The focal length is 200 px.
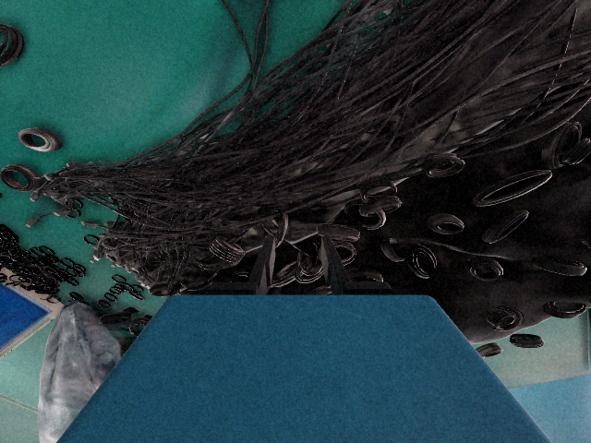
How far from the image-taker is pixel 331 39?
0.716 ft

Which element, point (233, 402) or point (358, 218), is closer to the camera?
point (233, 402)

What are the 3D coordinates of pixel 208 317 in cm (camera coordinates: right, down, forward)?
(-3.9, 4.3, 8.7)

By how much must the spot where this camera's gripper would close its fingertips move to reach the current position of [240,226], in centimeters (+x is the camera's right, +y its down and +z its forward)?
(-7.7, -1.7, 7.8)

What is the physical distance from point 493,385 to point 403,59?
275mm

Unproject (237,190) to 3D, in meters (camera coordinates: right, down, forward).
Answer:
(-0.072, -0.038, 0.244)

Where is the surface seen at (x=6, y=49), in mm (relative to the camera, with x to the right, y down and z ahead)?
(-369, -219, 249)

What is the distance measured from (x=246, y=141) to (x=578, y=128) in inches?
14.90

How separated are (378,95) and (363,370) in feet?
0.81

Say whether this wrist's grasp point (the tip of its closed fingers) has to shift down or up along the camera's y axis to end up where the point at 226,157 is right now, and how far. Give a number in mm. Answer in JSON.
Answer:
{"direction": "up", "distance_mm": 109}

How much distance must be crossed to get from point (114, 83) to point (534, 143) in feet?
1.79

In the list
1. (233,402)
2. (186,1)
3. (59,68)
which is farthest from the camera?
(59,68)

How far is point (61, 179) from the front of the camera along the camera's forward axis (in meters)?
0.31

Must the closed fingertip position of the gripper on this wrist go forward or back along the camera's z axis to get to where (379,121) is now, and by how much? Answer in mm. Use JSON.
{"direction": "forward", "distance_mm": 22}

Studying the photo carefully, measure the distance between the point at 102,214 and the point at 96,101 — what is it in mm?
190

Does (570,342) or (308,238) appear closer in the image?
(308,238)

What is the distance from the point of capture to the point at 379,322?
0.280ft

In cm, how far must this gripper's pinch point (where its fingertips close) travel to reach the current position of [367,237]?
11.8

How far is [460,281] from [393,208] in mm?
145

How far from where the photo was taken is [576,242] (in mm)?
251

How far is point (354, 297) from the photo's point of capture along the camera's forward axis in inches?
3.87

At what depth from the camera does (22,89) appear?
0.885 ft

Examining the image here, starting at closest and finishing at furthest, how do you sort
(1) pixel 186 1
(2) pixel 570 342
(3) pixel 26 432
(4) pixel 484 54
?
(4) pixel 484 54 → (1) pixel 186 1 → (2) pixel 570 342 → (3) pixel 26 432

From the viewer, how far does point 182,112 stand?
26.9 cm

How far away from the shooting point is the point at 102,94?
10.45 inches

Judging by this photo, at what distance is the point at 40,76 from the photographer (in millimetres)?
261

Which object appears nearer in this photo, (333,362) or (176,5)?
(333,362)
